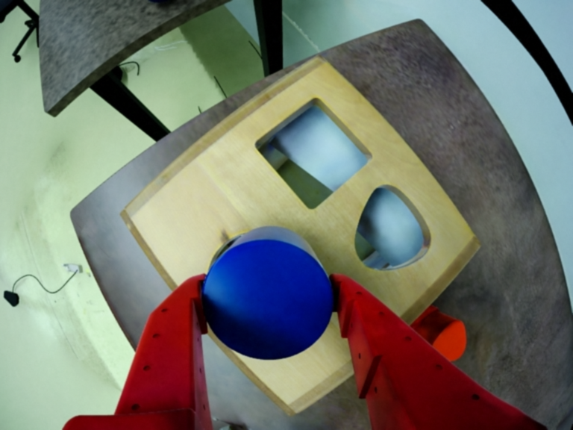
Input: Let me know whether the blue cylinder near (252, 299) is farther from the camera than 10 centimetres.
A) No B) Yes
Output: A
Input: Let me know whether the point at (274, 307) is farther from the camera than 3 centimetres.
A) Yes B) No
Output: A
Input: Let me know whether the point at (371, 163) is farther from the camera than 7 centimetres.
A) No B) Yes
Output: B
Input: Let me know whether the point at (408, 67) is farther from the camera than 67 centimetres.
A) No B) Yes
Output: A
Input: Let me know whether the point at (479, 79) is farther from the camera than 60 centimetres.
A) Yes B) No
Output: B
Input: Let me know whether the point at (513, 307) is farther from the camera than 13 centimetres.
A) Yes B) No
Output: A
